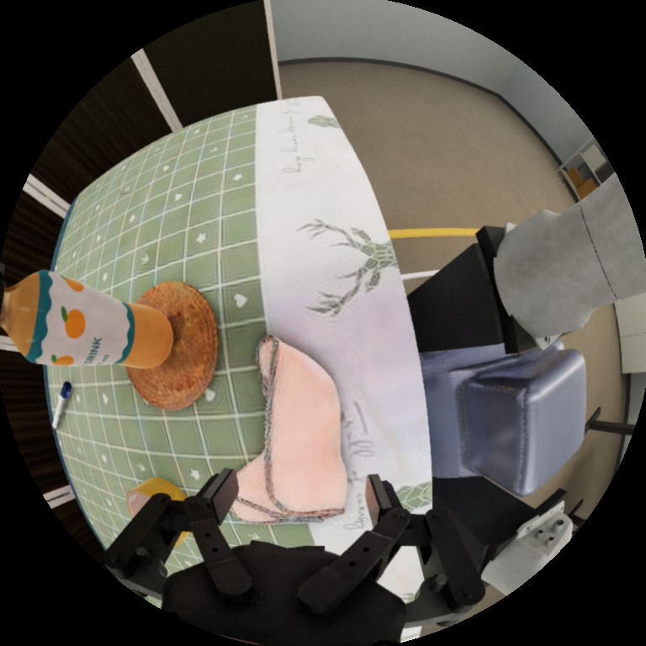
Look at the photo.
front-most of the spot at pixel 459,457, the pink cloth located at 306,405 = pink cloth located at 306,405
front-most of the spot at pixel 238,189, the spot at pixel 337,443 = spot at pixel 337,443
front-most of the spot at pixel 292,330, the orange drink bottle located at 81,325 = orange drink bottle located at 81,325
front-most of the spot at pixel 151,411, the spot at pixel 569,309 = spot at pixel 569,309
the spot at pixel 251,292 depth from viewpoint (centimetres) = 23.4
